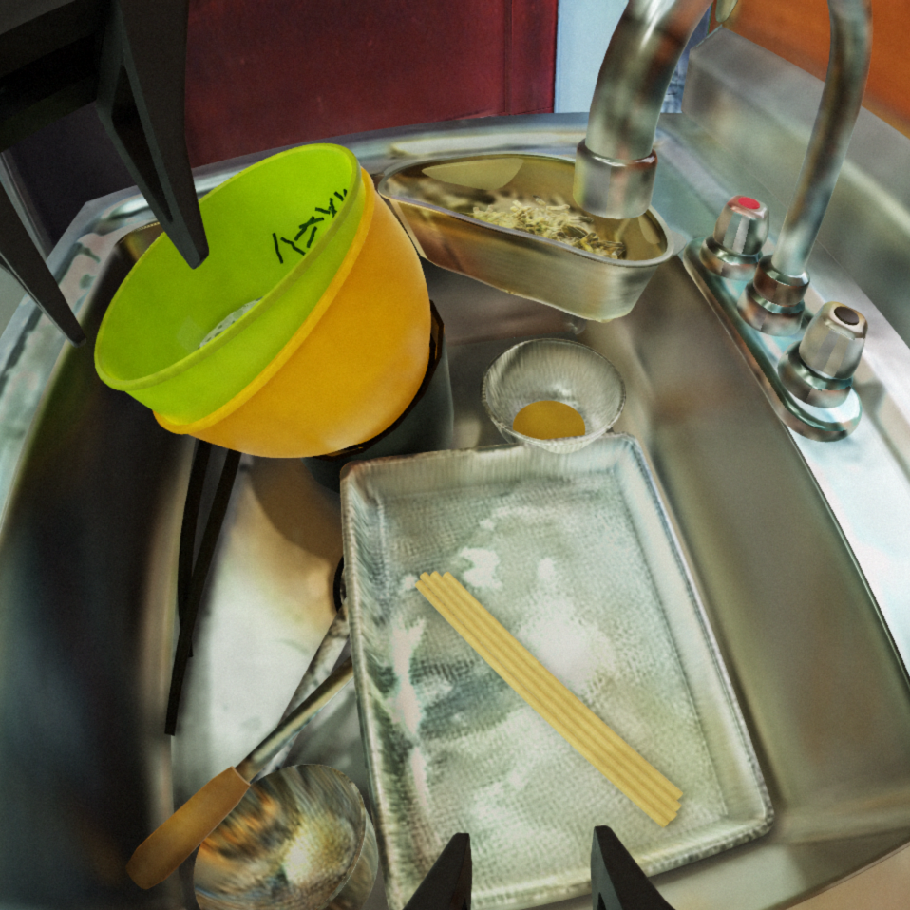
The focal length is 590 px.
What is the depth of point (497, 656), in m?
0.36
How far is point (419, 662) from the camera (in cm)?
35.6
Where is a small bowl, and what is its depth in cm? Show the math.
Pixel: (590, 389)
Endpoints: (481, 379), (623, 409)
Apparent span = √((623 − 481)² + (409 − 379)²) = 145 px
Physical span ≈ 11.3 cm
Depth = focal length × physical span / apparent span = 590 × 11.3 / 145 = 46.0 cm
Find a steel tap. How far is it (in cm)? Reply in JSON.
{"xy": [821, 406], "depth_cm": 25.3}
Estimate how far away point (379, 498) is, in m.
0.43
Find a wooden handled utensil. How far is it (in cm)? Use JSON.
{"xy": [197, 819], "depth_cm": 25.2}
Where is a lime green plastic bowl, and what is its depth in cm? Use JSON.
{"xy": [198, 361], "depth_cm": 25.9}
